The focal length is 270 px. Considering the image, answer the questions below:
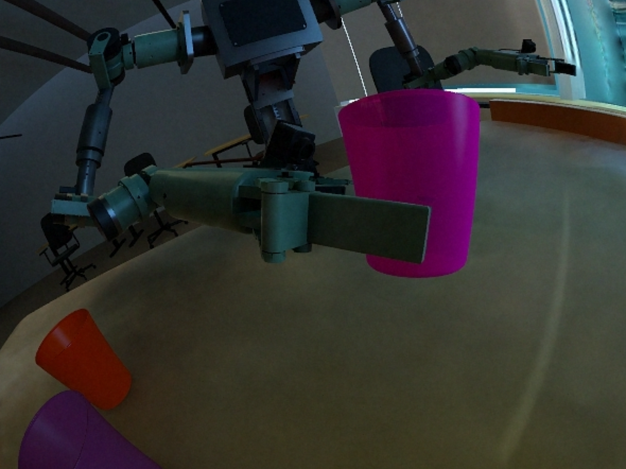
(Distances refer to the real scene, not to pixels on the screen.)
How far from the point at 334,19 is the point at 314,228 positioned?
78.8 centimetres

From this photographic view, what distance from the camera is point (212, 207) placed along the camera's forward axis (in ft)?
0.538

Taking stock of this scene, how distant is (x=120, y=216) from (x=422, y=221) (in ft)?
1.013

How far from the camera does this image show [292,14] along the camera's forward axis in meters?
0.549

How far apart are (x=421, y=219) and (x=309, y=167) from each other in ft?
3.033

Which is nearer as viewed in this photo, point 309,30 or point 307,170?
point 309,30

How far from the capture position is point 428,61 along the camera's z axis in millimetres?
1389

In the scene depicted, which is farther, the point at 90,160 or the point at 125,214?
the point at 90,160

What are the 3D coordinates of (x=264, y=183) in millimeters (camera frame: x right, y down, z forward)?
(-19, -20, 107)

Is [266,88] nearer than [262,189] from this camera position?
No

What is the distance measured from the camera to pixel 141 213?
284 mm

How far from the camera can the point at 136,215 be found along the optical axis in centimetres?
28.4

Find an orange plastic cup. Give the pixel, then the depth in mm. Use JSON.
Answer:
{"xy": [82, 354], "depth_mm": 156}

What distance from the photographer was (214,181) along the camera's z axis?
0.538ft

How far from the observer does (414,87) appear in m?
0.841

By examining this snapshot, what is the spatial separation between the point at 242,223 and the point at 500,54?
661mm

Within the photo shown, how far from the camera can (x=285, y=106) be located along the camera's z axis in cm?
90.5

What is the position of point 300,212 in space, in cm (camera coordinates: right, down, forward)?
(-0.5, -0.9, 11.8)
